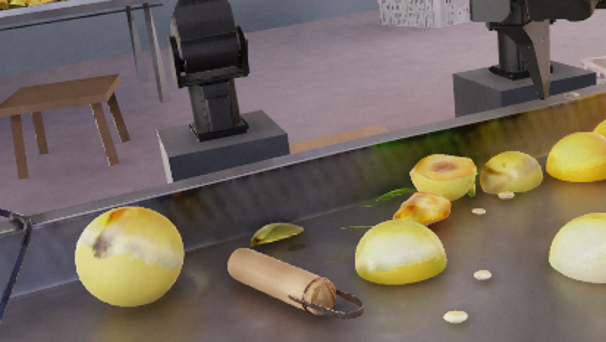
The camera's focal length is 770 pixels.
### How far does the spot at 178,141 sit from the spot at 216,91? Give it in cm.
~8.0 cm

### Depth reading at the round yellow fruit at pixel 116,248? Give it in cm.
~50.4 cm

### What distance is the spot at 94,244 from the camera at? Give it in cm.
~51.1 cm

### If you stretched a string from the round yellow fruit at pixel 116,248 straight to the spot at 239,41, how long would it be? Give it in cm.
~44.6 cm

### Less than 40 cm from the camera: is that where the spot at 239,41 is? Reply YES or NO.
NO

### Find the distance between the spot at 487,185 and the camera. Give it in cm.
~64.3 cm

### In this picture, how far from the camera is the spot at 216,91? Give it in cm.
~91.4 cm

